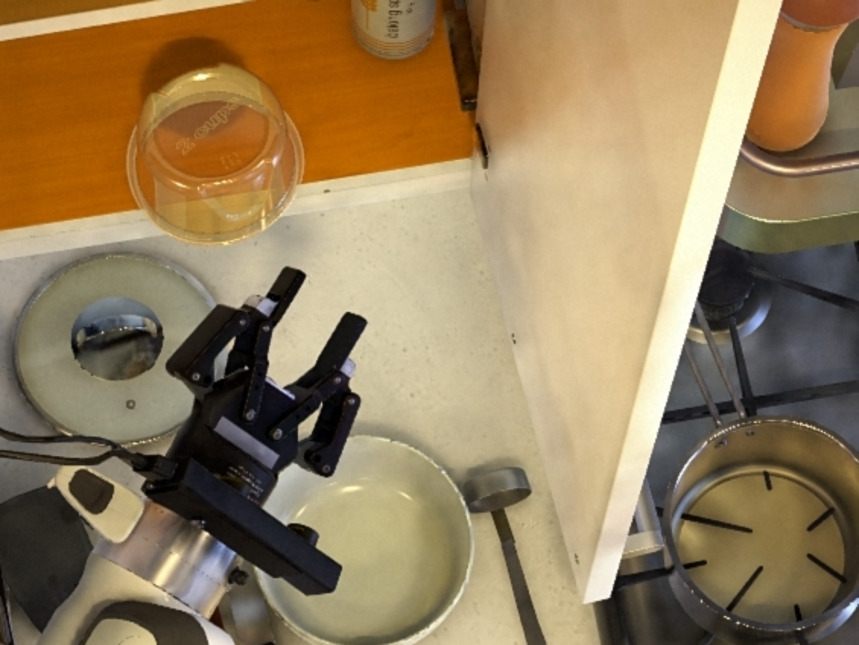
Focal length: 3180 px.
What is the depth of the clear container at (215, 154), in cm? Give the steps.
Actual span ~ 11.7 cm
Edge pixels: (165, 83), (258, 234)
Apparent span = sqrt((258 - 165)**2 + (234 - 83)**2) = 177 px
Distance = focal length * actual span / apparent span = 3180 * 11.7 / 177 = 210.2 cm
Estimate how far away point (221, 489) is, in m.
1.971
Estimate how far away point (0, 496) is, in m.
2.627
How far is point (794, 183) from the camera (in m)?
1.850
